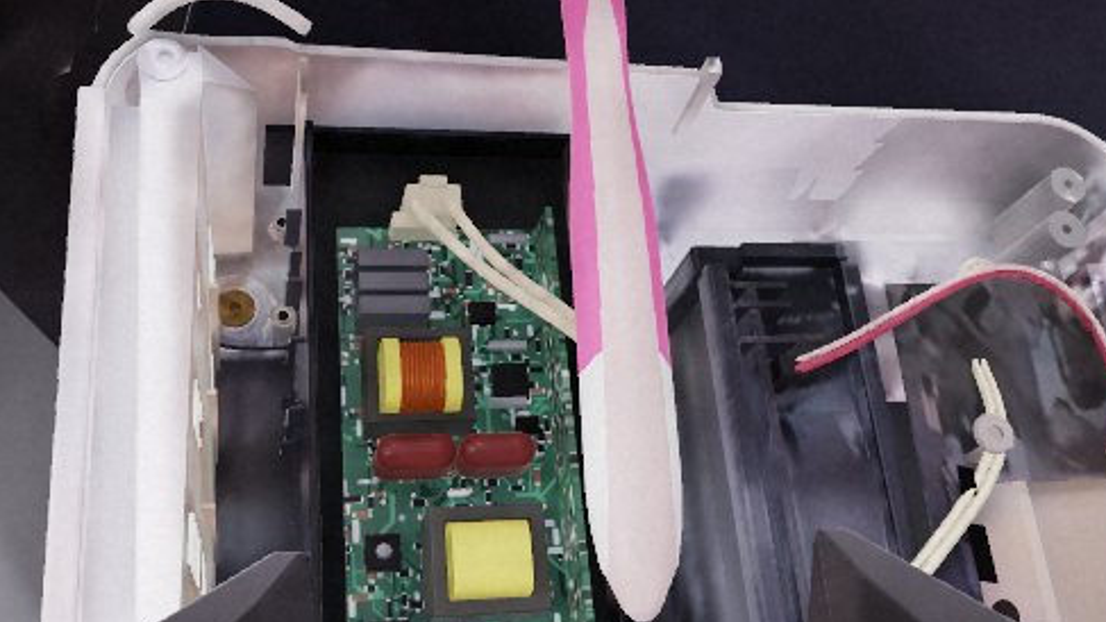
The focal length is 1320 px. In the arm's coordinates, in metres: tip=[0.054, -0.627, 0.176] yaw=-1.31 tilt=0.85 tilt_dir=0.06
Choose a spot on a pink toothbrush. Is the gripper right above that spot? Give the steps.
Pink toothbrush: at (637, 480)
Going straight down, the gripper lands: below the image
Error right in the image ≈ 0.014 m
Error up in the image ≈ 0.018 m
Image right, in the arm's axes = (cos(yaw), sin(yaw)) = (cos(-1.31), sin(-1.31)) = (0.258, -0.966)
Image up, in the arm's axes = (-sin(yaw), cos(yaw)) = (0.966, 0.258)
Move = error right × image right + error up × image up = 0.014 × (0.258, -0.966) + 0.018 × (0.966, 0.258) = (0.021, -0.009) m
Goal = tip + move = (0.054, -0.627) + (0.021, -0.009) = (0.075, -0.636) m
Length of the move = √(0.021² + (-0.009)²) = 0.023 m
Lined up (within 0.02 m)? 0.023 ≥ 0.02, so no
